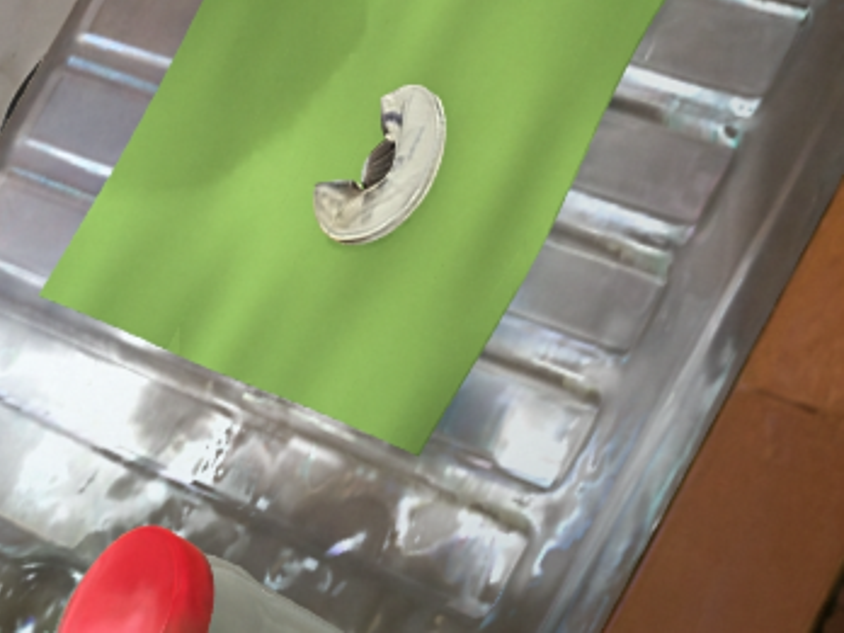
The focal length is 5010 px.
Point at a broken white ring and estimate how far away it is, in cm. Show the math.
Position in the image: (415, 137)
Edge pixels: (333, 239), (439, 99)
Apparent size = √((439 - 333)² + (239 - 99)²) = 176 px
Actual size ≈ 6.9 cm
Distance = focal length · actual size / apparent size = 5010 · 6.9 / 176 = 196.4 cm
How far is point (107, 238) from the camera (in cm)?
212.0
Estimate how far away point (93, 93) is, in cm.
220.0
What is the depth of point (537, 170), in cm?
192.2
